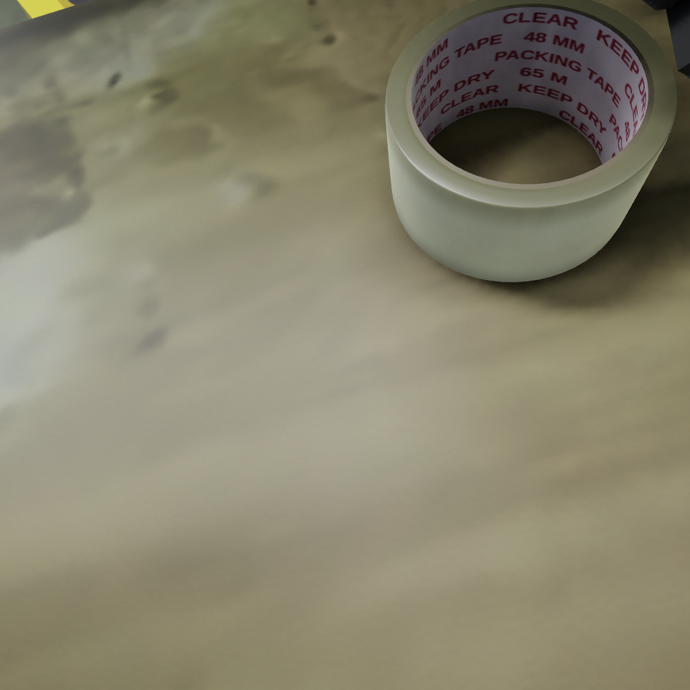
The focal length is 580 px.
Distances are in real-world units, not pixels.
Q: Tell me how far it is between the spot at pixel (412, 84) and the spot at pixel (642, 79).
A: 7.5 cm.
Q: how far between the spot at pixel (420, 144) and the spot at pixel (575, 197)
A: 5.2 cm.
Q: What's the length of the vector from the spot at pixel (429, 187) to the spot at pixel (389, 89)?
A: 4.1 cm.
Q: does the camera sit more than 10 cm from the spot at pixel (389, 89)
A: Yes.
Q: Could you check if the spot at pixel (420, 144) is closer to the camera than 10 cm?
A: No.
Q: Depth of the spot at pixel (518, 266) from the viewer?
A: 20.7 cm.
